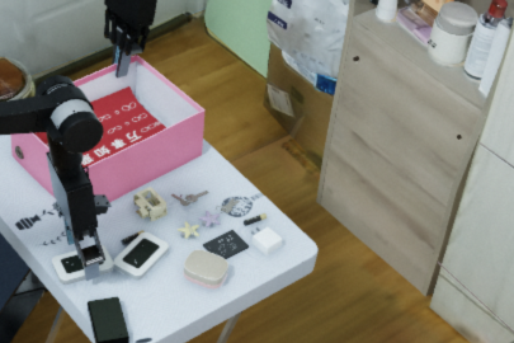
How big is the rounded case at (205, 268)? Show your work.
Real span ≈ 7.5 cm
Endpoints: (184, 261), (227, 276)
Span in pixels = √((227 − 184)² + (276 − 261)²) = 46 px
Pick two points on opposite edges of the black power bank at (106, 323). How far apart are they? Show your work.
Real span ≈ 5.2 cm
Endpoints: (91, 327), (124, 319)
Span in pixels = √((124 − 91)² + (327 − 319)²) = 34 px
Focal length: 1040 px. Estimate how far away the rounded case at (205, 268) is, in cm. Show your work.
Depth = focal length × real span ÷ span in pixels = 1040 × 7.5 ÷ 46 = 169.6 cm
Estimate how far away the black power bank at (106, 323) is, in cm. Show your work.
Depth = focal length × real span ÷ span in pixels = 1040 × 5.2 ÷ 34 = 159.1 cm
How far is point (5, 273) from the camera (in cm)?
222.7
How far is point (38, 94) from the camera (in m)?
1.420
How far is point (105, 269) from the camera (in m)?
1.708
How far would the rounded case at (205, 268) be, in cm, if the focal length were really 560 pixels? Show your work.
Depth = focal length × real span ÷ span in pixels = 560 × 7.5 ÷ 46 = 91.3 cm
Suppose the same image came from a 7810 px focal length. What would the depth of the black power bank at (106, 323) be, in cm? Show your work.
Depth = focal length × real span ÷ span in pixels = 7810 × 5.2 ÷ 34 = 1194.5 cm
